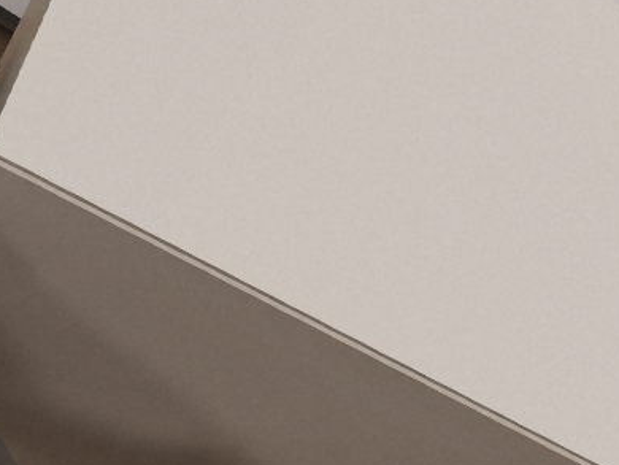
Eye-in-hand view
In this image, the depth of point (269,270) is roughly 128 millimetres.
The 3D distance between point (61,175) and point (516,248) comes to 75 millimetres.
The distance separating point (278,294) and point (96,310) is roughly 27 millimetres.
